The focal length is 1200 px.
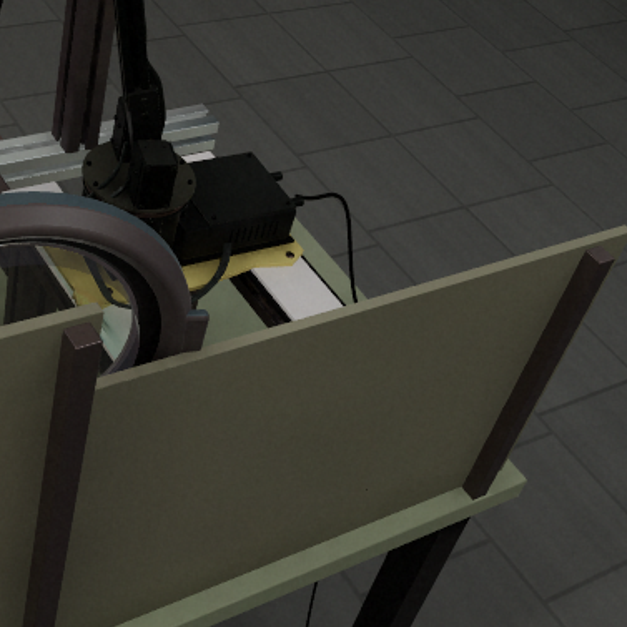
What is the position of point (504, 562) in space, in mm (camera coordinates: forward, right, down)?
(2194, 344, 451)

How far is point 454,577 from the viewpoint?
2.141 m

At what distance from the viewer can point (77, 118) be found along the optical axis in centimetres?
124.7

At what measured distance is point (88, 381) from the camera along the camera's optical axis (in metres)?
0.762

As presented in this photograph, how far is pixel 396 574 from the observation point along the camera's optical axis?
1.438m

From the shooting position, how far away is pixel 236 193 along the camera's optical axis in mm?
1103

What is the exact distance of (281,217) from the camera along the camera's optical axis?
3.630 feet

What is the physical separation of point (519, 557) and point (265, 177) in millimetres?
1292

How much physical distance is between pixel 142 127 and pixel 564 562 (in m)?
1.510

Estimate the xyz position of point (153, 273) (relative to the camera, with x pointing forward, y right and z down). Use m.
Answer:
(0.784, -0.105, -0.026)

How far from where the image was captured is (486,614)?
6.888ft

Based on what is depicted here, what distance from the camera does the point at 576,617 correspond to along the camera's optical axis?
2.144 meters

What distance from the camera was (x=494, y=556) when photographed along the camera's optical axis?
7.217 ft

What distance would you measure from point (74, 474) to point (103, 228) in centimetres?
18.5

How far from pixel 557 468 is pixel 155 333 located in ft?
5.533

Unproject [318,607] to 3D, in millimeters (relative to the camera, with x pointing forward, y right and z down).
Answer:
(2021, 8, 496)

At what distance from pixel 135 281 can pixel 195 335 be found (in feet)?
0.205
